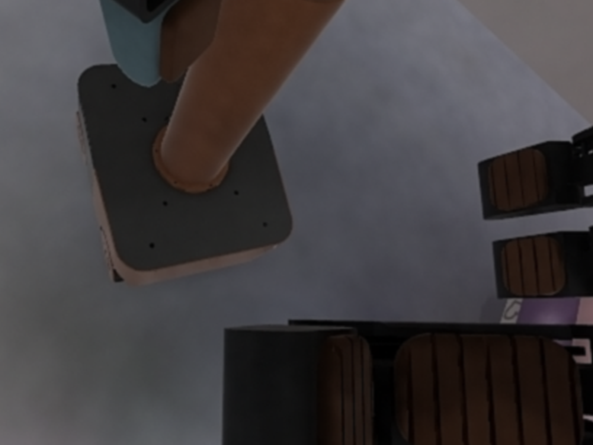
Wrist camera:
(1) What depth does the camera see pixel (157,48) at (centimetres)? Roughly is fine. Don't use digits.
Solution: Eight centimetres
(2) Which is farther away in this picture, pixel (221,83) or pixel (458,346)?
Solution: Pixel (221,83)
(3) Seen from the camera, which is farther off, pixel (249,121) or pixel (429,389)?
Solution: Pixel (249,121)
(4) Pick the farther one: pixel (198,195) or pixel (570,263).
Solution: Pixel (198,195)
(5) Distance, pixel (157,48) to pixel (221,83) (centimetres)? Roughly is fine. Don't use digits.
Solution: Sixty centimetres
